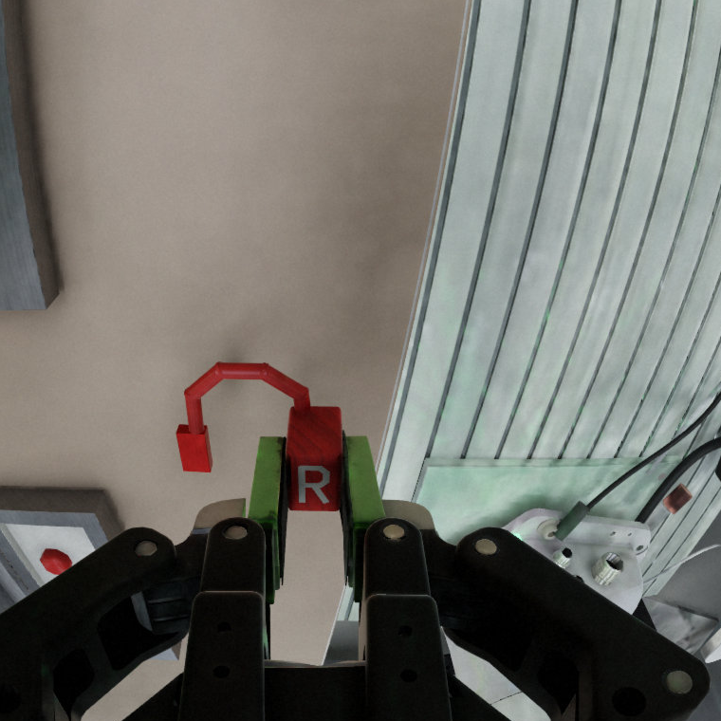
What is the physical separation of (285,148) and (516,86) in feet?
0.65

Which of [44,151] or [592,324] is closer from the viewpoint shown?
[44,151]

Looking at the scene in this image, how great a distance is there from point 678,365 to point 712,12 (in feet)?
0.91

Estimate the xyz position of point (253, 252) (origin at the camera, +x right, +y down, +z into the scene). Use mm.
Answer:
(-36, -36, 178)

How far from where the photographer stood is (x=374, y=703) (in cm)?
6.8

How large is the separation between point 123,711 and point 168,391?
0.38m

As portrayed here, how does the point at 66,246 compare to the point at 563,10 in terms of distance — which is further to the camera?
the point at 563,10

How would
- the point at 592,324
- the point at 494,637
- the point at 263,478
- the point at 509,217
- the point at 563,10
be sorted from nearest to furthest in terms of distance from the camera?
the point at 494,637 → the point at 263,478 → the point at 563,10 → the point at 509,217 → the point at 592,324

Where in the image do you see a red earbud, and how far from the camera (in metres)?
[312, 486], 0.146 metres

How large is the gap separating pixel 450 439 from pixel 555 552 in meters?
0.14

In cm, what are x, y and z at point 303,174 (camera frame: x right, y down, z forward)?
(-1.8, -5.9, 16.6)

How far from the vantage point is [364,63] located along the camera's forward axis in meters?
0.15

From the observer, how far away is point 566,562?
0.42 m

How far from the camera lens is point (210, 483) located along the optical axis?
234mm

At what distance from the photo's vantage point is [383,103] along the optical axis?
156 mm

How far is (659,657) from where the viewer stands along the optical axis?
7.5cm

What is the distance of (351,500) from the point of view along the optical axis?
12.4 cm

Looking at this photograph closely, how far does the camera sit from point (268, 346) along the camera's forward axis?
0.20 meters
